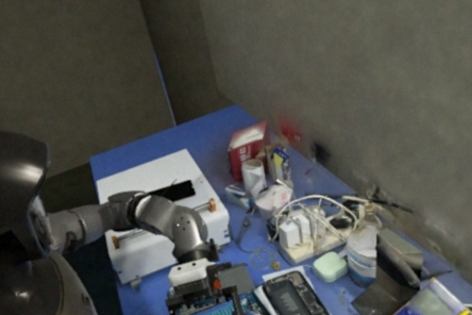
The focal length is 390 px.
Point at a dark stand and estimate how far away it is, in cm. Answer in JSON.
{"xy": [393, 249], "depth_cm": 59.5}
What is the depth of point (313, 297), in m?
0.682
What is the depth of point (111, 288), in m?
1.922
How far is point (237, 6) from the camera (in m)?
1.220
